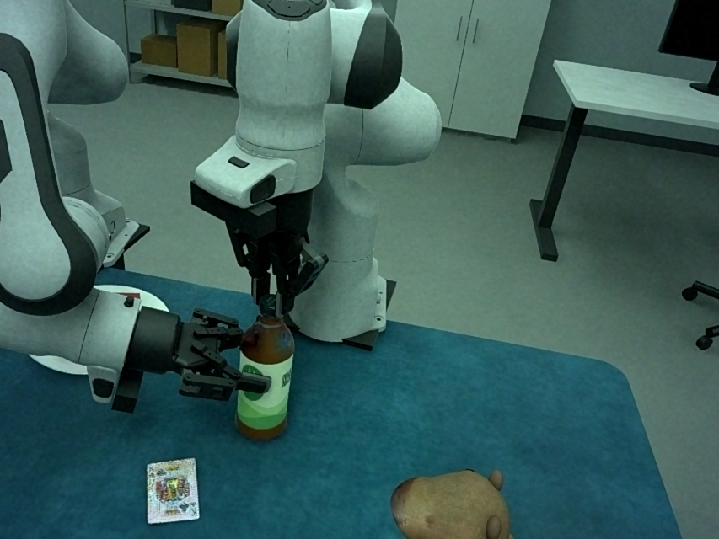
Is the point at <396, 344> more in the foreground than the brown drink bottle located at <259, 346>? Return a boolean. False
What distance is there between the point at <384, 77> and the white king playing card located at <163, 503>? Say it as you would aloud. Twenty-one inches
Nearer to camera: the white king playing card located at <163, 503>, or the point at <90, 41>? The white king playing card located at <163, 503>
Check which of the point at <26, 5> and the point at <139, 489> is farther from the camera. The point at <139, 489>
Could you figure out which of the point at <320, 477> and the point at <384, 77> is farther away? The point at <320, 477>
